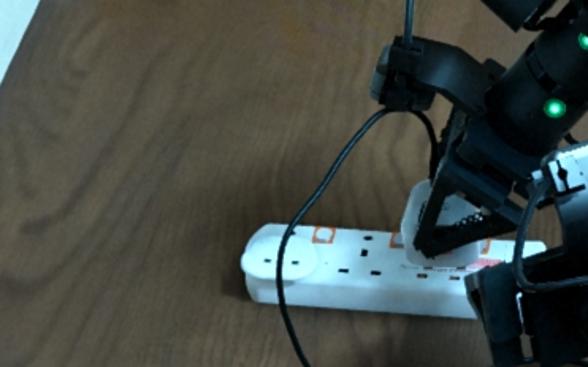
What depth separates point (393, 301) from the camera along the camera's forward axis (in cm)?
223.3

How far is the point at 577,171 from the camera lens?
198.1cm

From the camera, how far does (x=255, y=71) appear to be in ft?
8.197

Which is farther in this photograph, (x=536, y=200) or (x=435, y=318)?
(x=435, y=318)

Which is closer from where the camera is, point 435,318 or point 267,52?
point 435,318

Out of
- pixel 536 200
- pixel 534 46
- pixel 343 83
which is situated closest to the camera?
pixel 536 200

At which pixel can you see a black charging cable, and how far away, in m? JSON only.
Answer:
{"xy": [287, 318], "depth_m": 2.103}

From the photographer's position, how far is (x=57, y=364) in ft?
7.236

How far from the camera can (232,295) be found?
7.426ft

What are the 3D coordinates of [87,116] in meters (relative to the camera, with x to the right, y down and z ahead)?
(-0.154, -0.050, 2.456)

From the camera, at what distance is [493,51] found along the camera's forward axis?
2.511 meters

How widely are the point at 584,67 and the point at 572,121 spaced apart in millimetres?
49

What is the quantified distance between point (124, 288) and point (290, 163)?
188 millimetres

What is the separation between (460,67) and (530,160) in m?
0.077

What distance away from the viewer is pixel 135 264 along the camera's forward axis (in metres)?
2.297

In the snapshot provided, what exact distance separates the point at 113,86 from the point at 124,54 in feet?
0.148

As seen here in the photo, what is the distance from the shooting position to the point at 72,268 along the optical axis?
7.534 feet

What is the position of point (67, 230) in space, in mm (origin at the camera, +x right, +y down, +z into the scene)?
(-161, 33, 2335)
